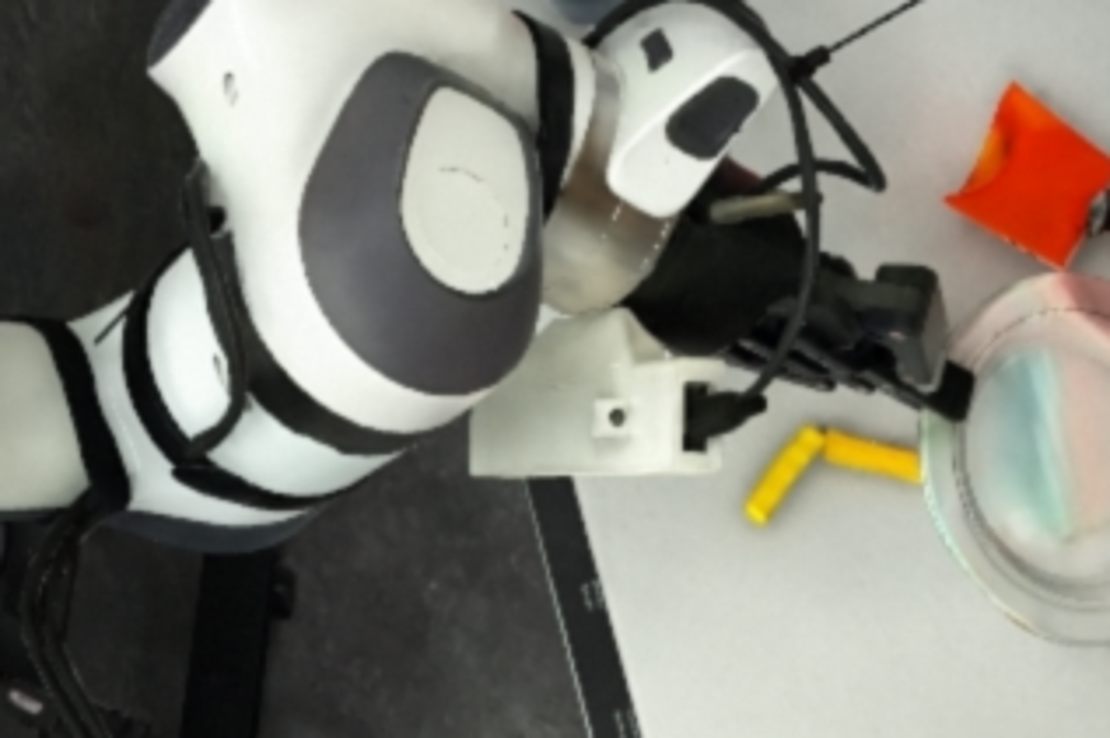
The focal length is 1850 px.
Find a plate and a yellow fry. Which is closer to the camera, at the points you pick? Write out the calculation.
Plate: at (1059, 473), depth ≈ 78.8 cm
Yellow fry: at (768, 494), depth ≈ 88.0 cm
Compare the depths: 78.8 < 88.0
Answer: plate
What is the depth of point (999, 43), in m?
0.945
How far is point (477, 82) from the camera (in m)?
0.593
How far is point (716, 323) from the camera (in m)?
0.668
